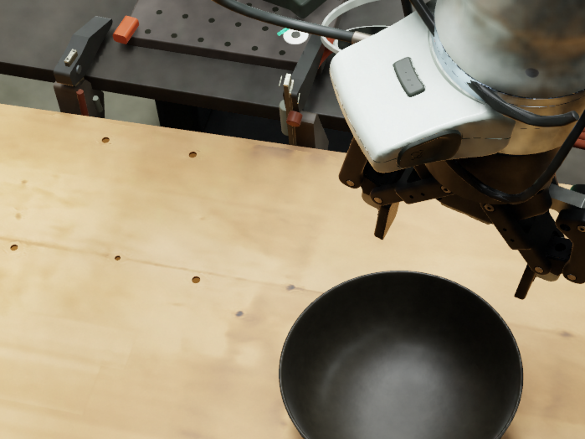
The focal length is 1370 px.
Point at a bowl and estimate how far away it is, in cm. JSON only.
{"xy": [369, 359], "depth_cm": 103.2}
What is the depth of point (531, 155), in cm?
67.2
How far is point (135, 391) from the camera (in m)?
1.045
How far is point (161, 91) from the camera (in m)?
1.215
